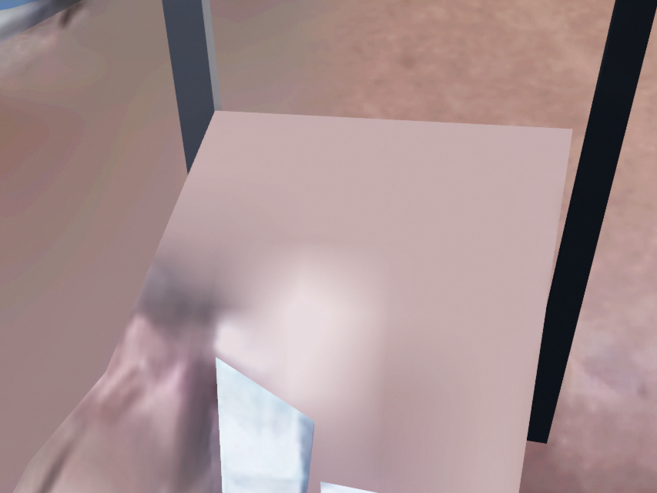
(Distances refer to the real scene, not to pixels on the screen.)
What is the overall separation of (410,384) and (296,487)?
112mm

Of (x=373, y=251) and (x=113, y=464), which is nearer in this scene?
(x=113, y=464)

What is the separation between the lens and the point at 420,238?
1019 millimetres

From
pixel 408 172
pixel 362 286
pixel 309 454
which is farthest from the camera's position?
pixel 408 172

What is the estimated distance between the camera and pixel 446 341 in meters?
0.962

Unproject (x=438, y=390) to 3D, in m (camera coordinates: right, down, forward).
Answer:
(0.075, 0.097, 0.937)

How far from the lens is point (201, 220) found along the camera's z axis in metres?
1.033

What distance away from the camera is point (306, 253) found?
3.320 ft

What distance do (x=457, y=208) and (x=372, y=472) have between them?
0.233 meters

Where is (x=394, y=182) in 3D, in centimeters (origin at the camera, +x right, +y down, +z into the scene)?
(5.0, -4.8, 105.2)

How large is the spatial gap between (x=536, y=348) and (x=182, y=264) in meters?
0.261

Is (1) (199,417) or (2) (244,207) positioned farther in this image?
(2) (244,207)

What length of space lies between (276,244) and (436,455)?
0.208 metres

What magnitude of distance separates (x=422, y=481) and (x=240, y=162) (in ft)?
1.004

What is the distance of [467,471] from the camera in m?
0.899

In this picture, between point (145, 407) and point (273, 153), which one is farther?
point (273, 153)

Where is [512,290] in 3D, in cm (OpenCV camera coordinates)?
(13.1, 3.1, 98.8)

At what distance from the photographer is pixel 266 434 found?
0.908 metres

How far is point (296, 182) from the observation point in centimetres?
105.4

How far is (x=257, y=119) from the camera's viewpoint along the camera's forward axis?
3.594ft

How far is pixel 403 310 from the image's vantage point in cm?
97.9

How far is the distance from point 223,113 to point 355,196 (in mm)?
136

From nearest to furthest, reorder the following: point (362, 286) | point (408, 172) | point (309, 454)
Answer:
point (309, 454), point (362, 286), point (408, 172)
